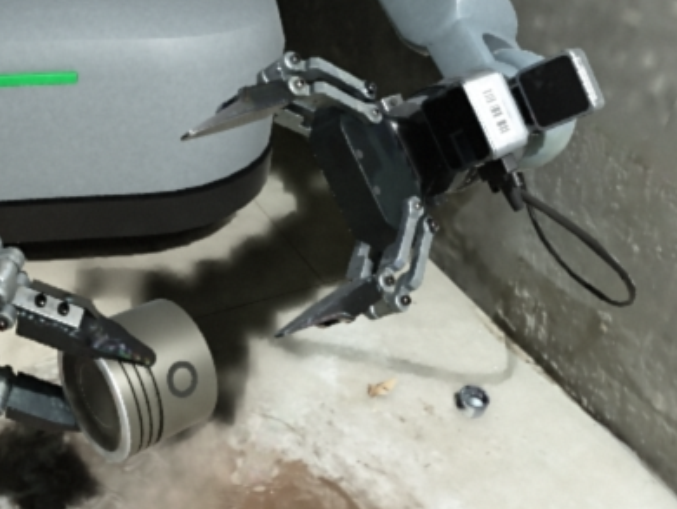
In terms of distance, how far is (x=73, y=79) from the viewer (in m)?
0.52

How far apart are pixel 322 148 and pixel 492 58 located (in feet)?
0.64

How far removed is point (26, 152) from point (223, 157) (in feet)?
0.62

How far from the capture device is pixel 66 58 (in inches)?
20.35

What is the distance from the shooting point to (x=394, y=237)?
1.108 feet

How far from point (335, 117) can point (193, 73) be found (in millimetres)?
281

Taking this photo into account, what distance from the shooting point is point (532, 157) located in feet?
1.52

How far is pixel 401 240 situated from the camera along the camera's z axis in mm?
322

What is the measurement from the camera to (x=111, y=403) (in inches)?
10.69

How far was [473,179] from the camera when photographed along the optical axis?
0.39 meters

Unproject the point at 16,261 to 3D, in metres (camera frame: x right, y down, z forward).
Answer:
(-0.126, 0.001, 0.242)

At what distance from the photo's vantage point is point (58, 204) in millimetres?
584

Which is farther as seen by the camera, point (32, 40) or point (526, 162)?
point (32, 40)

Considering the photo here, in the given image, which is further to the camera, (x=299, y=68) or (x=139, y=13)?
(x=139, y=13)

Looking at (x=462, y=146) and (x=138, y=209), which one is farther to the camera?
(x=138, y=209)

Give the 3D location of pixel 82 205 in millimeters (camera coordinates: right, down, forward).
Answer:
(-239, -47, 593)

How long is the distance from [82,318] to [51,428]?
75mm

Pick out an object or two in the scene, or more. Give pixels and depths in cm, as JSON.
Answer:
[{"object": "piston", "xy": [162, 395], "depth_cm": 27.2}]
